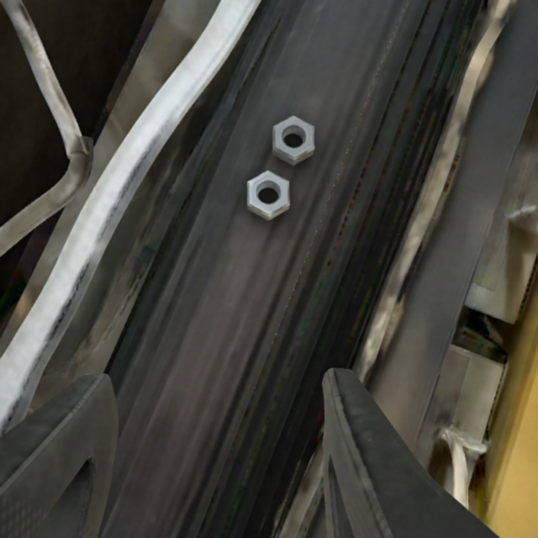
### Does the end effector have to travel left to line up with the spot at pixel (445,327)? Yes or no?
No.

### Does the end effector have to travel left to line up with the spot at pixel (503,450)? Yes or no?
No.

### Does the end effector have to travel left to line up with the spot at pixel (371,222)? Yes or no?
No.

### How far ahead of the fingertips is the steel nut located at (266,211), measured along the gripper's pointing direction in meters? Round it. Leave out the unit.
0.12

### how far till the fingertips are even with the spot at pixel (503,450)
Answer in meters. Round it. Leave out the unit.
0.14

